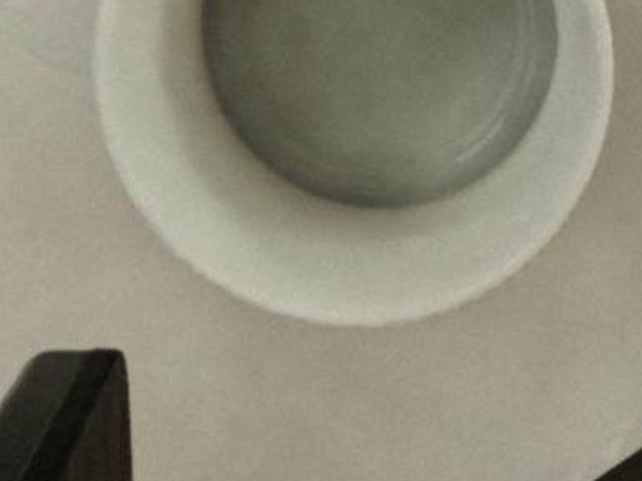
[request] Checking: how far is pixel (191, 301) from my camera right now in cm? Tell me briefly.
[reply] Close to 33.4 centimetres.
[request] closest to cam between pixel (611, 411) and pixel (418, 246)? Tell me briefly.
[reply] Closer: pixel (418, 246)
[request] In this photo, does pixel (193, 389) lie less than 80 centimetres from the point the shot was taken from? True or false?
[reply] True.
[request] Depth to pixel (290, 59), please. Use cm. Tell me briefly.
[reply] 30.8 centimetres, roughly.
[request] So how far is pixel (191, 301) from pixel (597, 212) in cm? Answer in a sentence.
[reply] The distance is about 10.7 centimetres.
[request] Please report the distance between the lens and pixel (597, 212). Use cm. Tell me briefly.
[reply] Roughly 31.6 centimetres.
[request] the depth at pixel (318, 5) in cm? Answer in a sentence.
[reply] It's roughly 30.4 centimetres from the lens.
